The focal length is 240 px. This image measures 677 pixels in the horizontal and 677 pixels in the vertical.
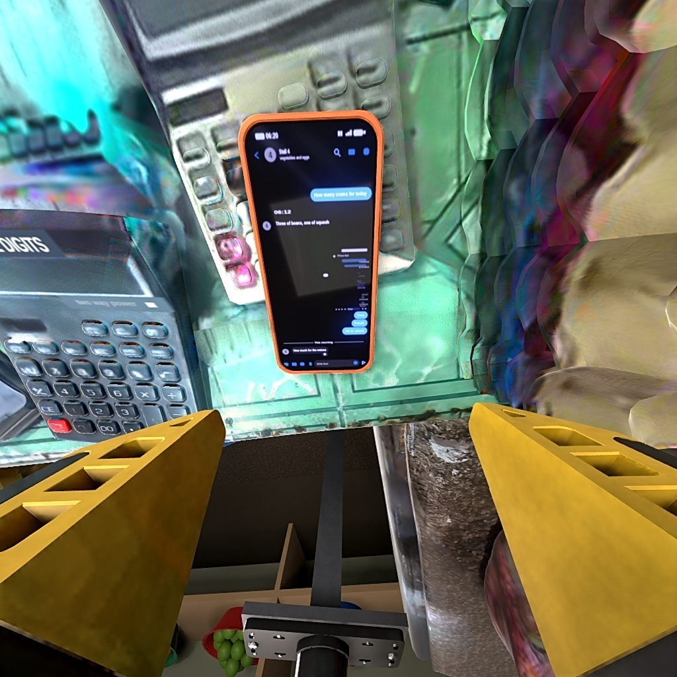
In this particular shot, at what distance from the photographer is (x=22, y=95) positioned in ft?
0.48

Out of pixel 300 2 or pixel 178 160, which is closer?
pixel 300 2

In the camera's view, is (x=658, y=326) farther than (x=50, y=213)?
No

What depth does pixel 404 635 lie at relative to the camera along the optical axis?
0.986 ft

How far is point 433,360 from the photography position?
195 millimetres

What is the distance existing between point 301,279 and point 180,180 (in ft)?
0.35

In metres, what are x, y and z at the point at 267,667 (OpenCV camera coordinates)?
(-0.280, 1.296, 0.931)

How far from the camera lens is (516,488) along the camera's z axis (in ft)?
0.22

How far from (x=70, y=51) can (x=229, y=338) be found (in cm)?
19.1

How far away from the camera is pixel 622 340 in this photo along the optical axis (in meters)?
0.09

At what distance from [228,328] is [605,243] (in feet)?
0.71

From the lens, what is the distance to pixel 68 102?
5.81 inches

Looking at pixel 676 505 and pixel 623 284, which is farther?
pixel 623 284

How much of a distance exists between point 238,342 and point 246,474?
4.507 feet

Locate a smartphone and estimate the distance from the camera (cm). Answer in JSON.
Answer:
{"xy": [309, 199], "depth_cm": 13.6}

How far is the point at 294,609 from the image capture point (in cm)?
30.3

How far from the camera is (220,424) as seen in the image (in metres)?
0.09

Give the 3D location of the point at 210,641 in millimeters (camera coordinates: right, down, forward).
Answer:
(-601, 1423, 1109)
